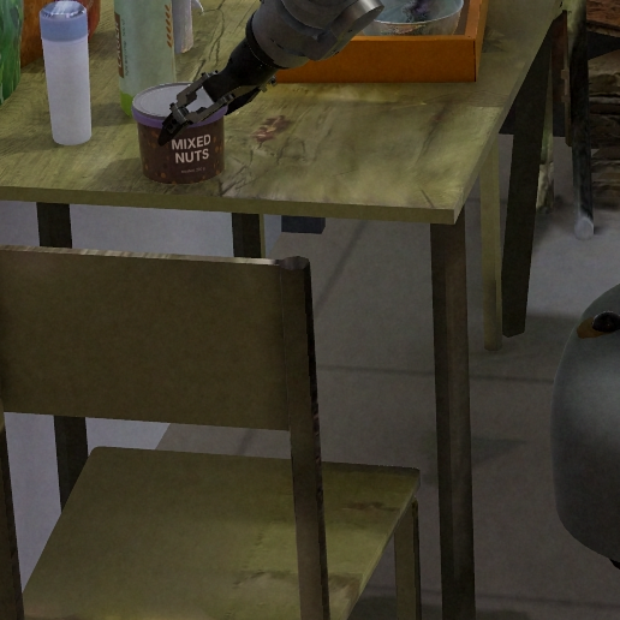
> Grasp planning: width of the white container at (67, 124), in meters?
That'd be about 0.05 metres.
